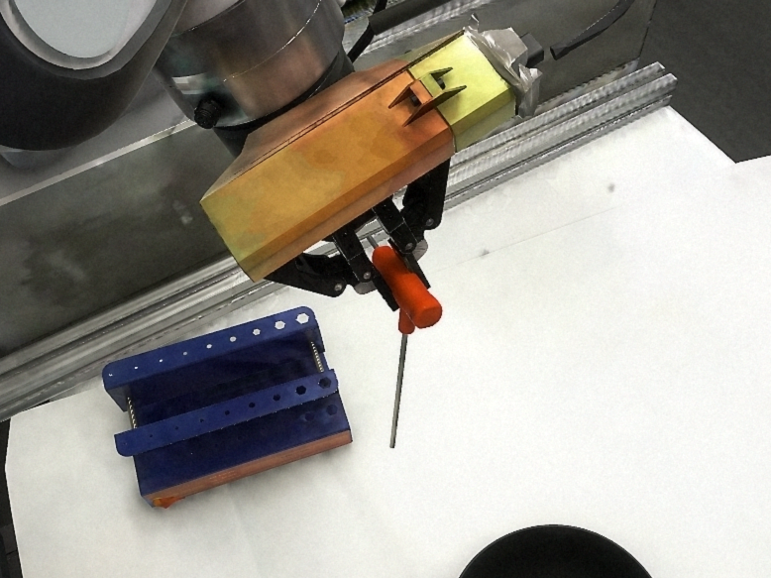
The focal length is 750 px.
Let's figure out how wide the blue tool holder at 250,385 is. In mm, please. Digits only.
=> 134
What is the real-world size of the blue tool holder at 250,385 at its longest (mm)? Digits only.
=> 190
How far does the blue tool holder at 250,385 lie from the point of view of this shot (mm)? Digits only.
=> 732
